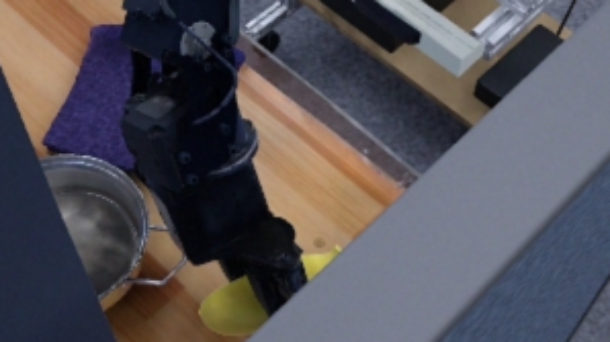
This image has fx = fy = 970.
Calculate the distance from the surface at (541, 117) to the surface at (404, 263). Report lengths in meters.
Taking depth into account, the surface at (541, 117) and the surface at (404, 263) are 0.08 m apart.
So how far is the surface at (207, 103) from the surface at (430, 140) in meters?
distance from the surface at (207, 103) to the surface at (430, 140) is roughly 0.95 m
Work out how far the surface at (430, 140) is from the camera's viewpoint. Report lengths in meters.
From the viewpoint of this photo, the surface at (430, 140) is 1.35 m away.
What is the Euclidean distance between the surface at (428, 130) and the surface at (314, 56) in meters?
Straight-line distance, the surface at (428, 130) to the surface at (314, 56): 0.21 m.
How far does the surface at (314, 56) lie from the point of view of this shot in meters?
Measured from the camera, the surface at (314, 56) is 1.42 m away.
What is the distance between the camera and the surface at (428, 130) in meters?
The camera sees the surface at (428, 130) at a depth of 1.36 m.
Depth of the surface at (404, 263) from the viewer in meters?
Relative to the camera, the surface at (404, 263) sits at a depth of 0.32 m.
Depth of the surface at (541, 117) from the viewer in meters?
The surface at (541, 117) lies at roughly 0.35 m from the camera.
